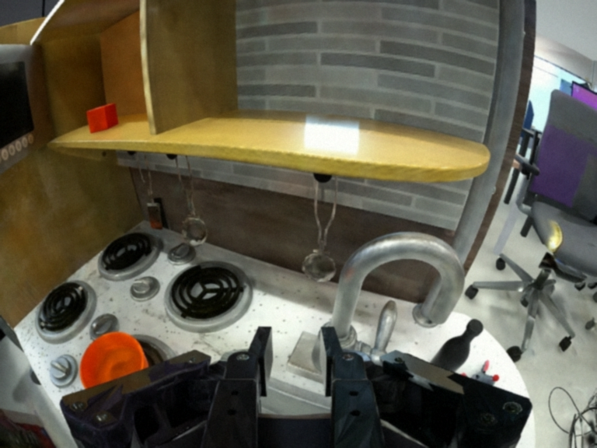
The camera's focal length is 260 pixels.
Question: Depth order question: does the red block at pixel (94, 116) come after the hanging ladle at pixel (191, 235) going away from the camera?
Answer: no

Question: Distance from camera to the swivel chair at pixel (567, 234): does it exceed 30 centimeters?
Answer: yes

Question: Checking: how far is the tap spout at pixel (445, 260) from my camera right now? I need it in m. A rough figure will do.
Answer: 0.15 meters

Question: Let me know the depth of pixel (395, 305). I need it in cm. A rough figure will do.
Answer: 25 centimeters

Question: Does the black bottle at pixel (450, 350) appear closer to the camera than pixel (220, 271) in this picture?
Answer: yes

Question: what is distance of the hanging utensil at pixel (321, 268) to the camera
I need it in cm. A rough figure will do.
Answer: 31 centimeters

